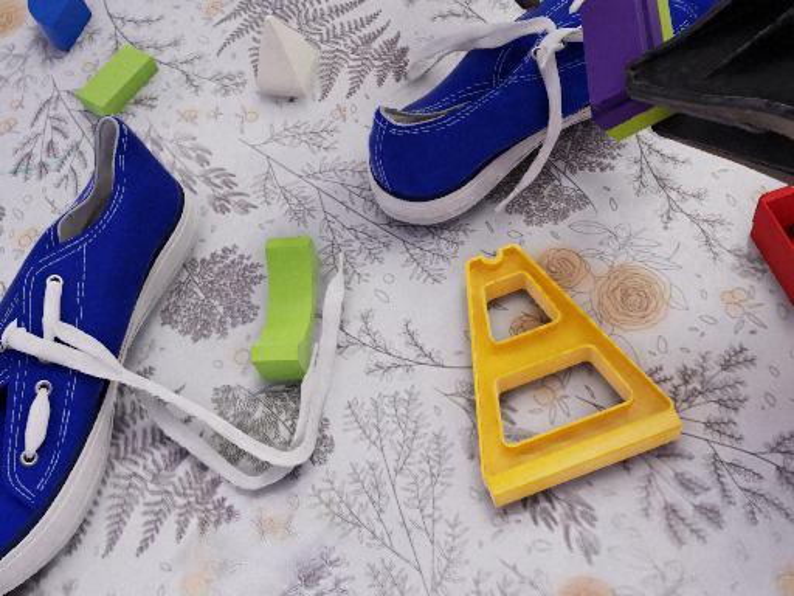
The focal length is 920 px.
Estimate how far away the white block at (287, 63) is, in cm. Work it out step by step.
Real span ≈ 4.2 cm
Opposite edges: (284, 95), (292, 29)
Span in the image = √((292 - 284)² + (95 - 29)²) = 66 px
Distance from the camera = focal length × real span / span in the image = 920 × 4.2 / 66 = 58.5 cm
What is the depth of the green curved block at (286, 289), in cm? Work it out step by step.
Real span ≈ 7.9 cm
Opposite edges: (278, 380), (292, 237)
Span in the image = √((292 - 278)² + (380 - 237)²) = 144 px
Distance from the camera = focal length × real span / span in the image = 920 × 7.9 / 144 = 50.5 cm
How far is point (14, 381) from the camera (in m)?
0.460
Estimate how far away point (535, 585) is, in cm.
42.1
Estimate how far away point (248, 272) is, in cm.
53.1
